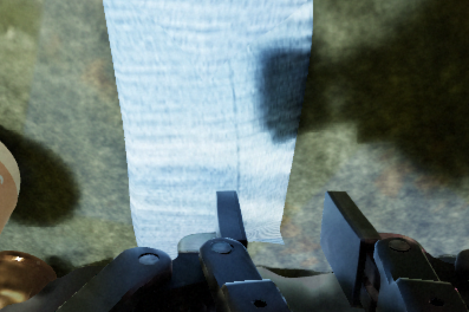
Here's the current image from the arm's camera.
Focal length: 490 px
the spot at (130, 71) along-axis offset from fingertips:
57 mm
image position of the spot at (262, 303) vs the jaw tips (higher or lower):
lower
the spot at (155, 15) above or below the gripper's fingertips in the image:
above
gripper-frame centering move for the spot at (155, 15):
left 43 mm, up 65 mm
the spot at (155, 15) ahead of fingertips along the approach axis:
48 mm
